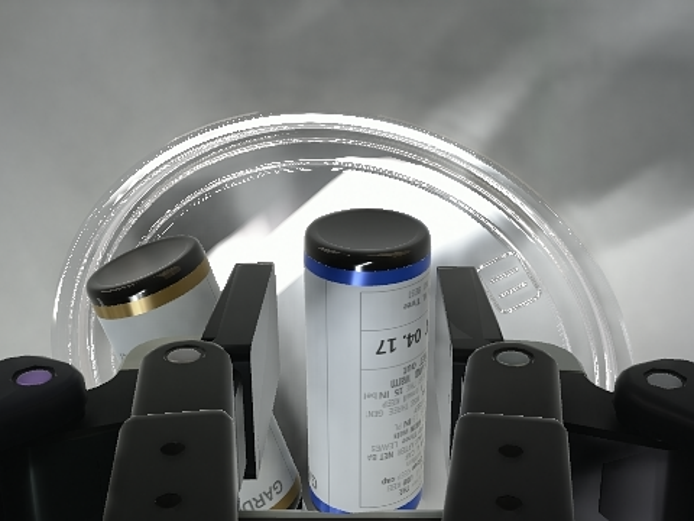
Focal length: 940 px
- camera-to-point at <258, 282> distance (m): 0.156
- camera depth of the point at <610, 148> (m): 0.173
- the point at <603, 203> depth estimate (m): 0.178
- the point at <678, 502> distance to camera (m): 0.115
- shallower of the point at <333, 29> and the point at <142, 450>: point at <142, 450>
- the point at <524, 104> depth estimate (m): 0.173
